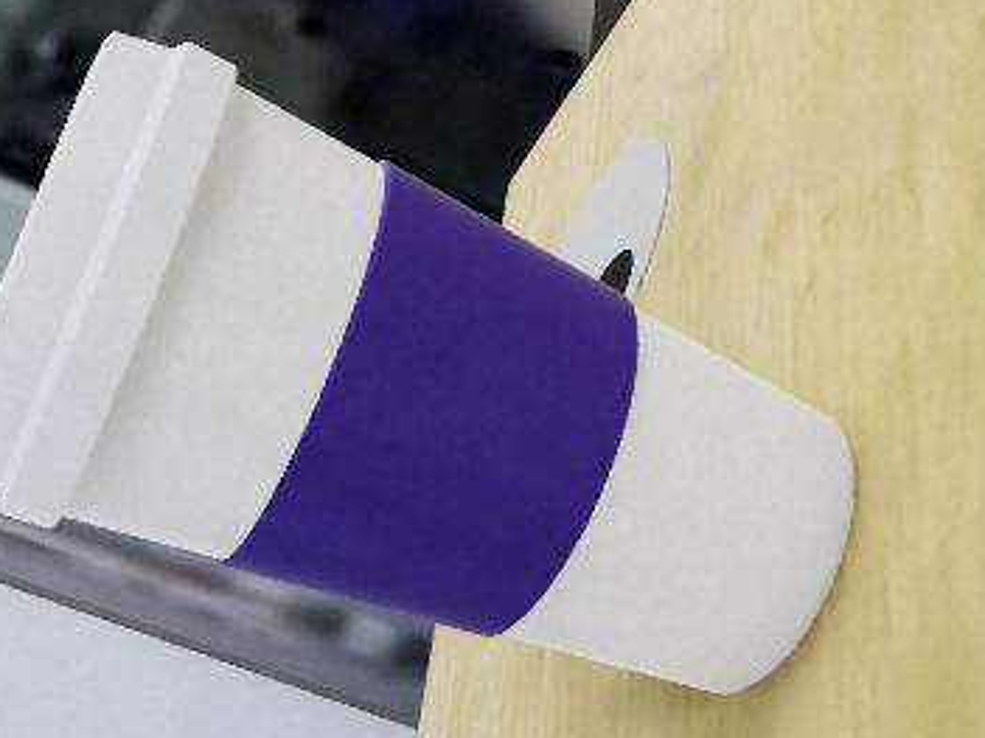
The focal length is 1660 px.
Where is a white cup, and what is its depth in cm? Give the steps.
Pixel: (520, 503)
Endpoints: (418, 619), (563, 261)
Span in the image = √((563 - 418)² + (619 - 261)²) = 386 px
Physical span ≈ 7.5 cm
Distance from the camera = focal length × physical span / span in the image = 1660 × 7.5 / 386 = 32.3 cm
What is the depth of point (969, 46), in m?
0.36
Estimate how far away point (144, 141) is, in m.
0.28
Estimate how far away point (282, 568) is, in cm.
31.3
